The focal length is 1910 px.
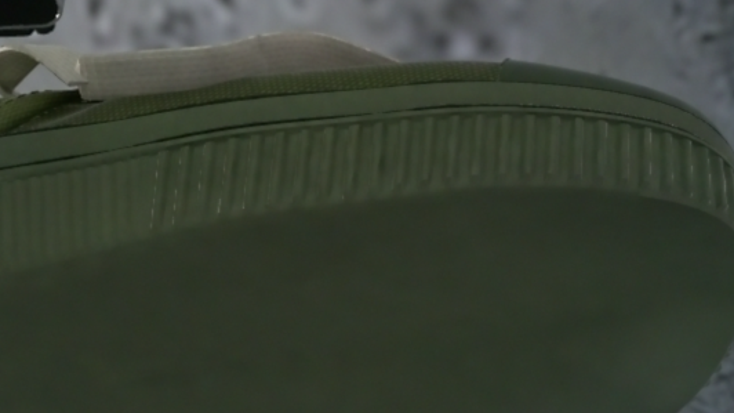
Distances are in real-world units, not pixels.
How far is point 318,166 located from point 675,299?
0.075 meters

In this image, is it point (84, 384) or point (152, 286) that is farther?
point (84, 384)

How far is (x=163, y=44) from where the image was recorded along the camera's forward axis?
763mm

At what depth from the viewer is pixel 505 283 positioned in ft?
1.111

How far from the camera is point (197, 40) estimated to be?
0.759 m

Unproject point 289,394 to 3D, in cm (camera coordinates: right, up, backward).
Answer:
(-1.5, -3.5, -35.9)

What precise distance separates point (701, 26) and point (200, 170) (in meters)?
0.418

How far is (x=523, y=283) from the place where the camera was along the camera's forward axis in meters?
0.339

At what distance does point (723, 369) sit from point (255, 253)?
1.439 ft

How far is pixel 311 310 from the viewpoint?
1.113 ft

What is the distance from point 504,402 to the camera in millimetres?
363

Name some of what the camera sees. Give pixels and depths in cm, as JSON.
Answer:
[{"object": "olive green shoe", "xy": [402, 276], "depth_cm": 33.3}]

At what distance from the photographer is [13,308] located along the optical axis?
33.6 centimetres

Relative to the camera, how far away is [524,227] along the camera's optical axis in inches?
12.72

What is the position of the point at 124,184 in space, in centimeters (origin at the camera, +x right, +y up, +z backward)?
(-4.2, 0.4, -32.6)

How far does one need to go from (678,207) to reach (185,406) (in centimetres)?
10.1
